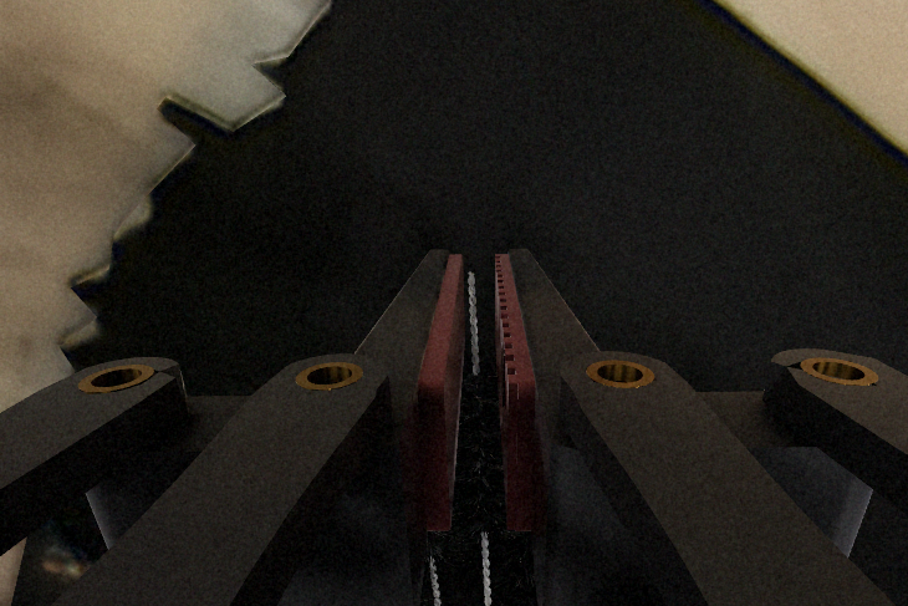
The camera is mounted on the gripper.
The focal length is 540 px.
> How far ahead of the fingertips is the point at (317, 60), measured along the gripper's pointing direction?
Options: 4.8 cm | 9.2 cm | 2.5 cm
2.5 cm
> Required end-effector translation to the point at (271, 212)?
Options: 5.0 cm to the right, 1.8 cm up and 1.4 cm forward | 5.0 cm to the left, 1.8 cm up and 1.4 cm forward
5.0 cm to the left, 1.8 cm up and 1.4 cm forward
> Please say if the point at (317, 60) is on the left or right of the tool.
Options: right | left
left
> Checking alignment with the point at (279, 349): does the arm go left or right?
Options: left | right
left
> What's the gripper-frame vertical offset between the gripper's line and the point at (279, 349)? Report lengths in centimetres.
1.4 cm down
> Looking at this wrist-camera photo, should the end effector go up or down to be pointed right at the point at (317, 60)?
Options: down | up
up
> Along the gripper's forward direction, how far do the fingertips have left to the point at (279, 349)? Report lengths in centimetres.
0.6 cm
